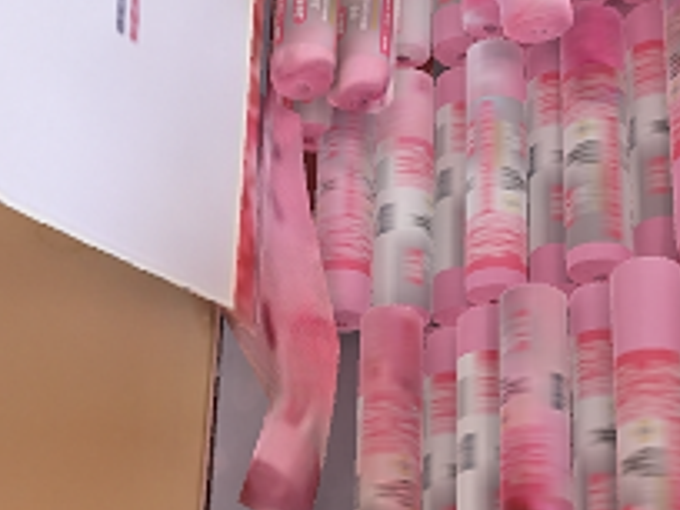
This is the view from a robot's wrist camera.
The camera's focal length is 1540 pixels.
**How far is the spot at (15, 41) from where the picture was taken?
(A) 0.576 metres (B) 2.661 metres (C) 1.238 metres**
A

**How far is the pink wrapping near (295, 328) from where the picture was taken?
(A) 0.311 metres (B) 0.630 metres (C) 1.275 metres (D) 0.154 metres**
B

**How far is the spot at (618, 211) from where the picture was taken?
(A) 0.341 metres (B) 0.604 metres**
B

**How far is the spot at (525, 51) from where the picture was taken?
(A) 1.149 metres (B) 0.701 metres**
B

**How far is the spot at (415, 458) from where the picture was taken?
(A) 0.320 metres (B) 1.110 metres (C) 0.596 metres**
C

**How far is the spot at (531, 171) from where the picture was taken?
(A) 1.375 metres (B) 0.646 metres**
B

